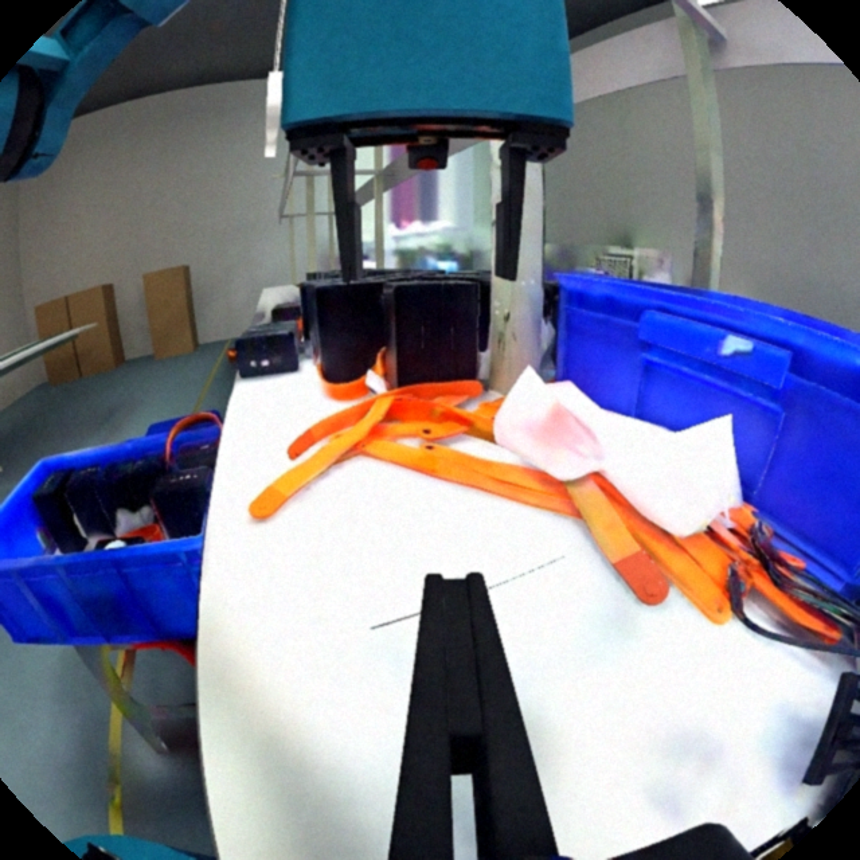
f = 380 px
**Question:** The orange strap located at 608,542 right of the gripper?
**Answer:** Yes.

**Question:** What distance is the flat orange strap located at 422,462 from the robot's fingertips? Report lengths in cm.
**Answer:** 24 centimeters.

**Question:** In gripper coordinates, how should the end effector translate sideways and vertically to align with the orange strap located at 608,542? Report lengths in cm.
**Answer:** Right 11 centimeters, then down 7 centimeters.

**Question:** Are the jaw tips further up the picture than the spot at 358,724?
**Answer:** Yes.

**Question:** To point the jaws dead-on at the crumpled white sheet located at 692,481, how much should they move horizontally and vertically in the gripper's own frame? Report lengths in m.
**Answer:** Right 0.16 meters, then down 0.03 meters.

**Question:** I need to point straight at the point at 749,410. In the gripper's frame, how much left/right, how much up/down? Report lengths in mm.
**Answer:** Go 223 millimeters to the right and 16 millimeters up.

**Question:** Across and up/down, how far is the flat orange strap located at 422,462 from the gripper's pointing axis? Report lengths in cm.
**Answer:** Left 1 centimeter, then down 6 centimeters.

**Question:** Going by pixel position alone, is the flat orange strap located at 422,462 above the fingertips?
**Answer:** Yes.

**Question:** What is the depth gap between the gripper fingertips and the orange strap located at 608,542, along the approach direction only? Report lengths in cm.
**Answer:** 11 centimeters.

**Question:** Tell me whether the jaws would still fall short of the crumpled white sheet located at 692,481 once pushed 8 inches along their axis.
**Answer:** No.

